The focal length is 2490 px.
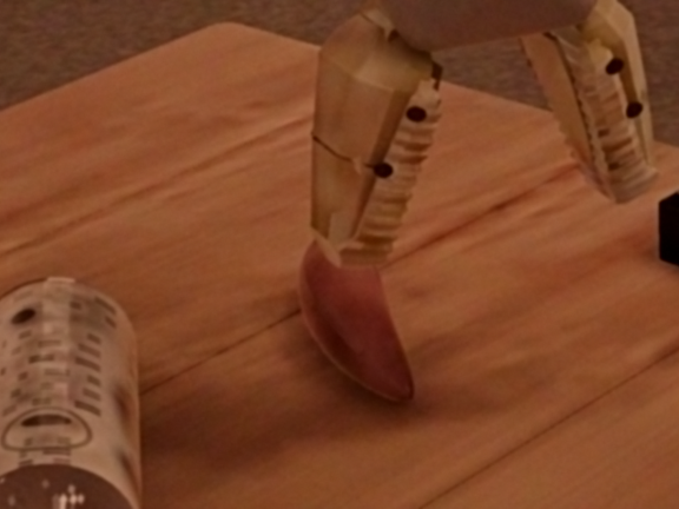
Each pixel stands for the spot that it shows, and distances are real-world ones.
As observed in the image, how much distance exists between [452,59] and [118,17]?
418 millimetres

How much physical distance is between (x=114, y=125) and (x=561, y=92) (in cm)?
43.0

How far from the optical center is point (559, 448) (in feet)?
3.21

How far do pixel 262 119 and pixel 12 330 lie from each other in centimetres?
36.7

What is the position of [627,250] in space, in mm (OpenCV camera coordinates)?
(131, -2, 1134)

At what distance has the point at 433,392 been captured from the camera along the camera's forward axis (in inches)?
40.39

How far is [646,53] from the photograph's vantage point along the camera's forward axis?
258.9 cm

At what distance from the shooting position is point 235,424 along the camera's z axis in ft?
3.33

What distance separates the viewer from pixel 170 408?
1030mm

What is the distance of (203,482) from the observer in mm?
973

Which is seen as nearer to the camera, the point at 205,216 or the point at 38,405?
the point at 38,405

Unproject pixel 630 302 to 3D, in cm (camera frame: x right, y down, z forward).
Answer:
(12.7, 2.1, 108.8)

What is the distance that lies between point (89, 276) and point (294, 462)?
206mm

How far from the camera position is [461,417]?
1006mm

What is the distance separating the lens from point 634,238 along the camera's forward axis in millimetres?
1145

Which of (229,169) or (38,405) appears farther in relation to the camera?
(229,169)

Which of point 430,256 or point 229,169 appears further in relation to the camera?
point 229,169
